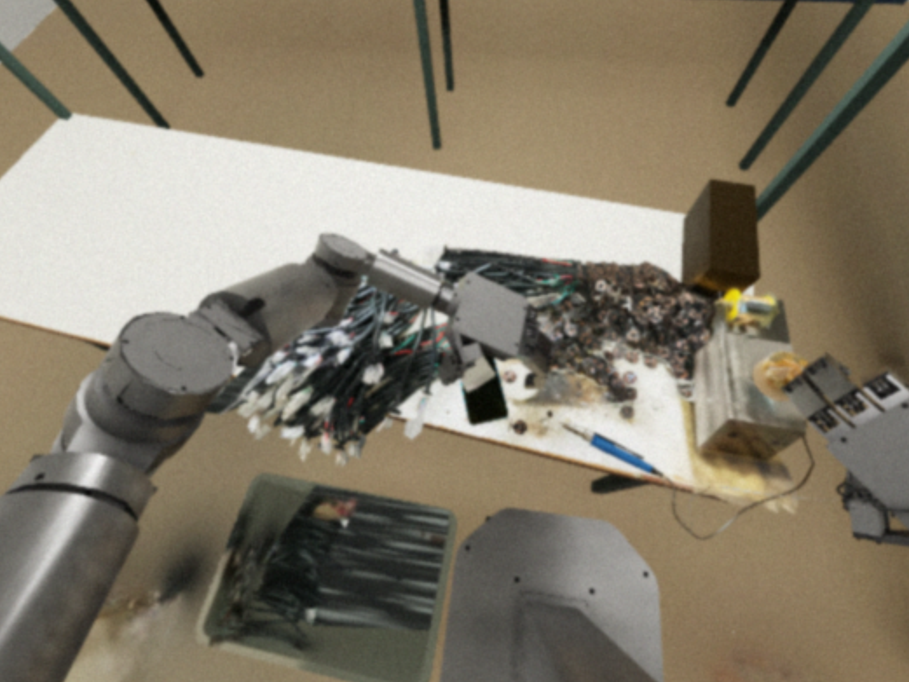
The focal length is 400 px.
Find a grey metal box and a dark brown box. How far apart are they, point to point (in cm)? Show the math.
Grey metal box: at (756, 416), depth ~ 61.2 cm
Dark brown box: at (707, 257), depth ~ 73.5 cm
Offset in the image plane ~ 26.5 cm
Depth offset = 73.5 - 61.2 = 12.3 cm
Total distance = sqrt(offset in the image plane**2 + depth offset**2) = sqrt(26.5**2 + 12.3**2) = 29.2 cm
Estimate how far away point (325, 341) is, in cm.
68.7
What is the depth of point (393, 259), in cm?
50.9
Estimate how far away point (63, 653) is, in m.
0.201
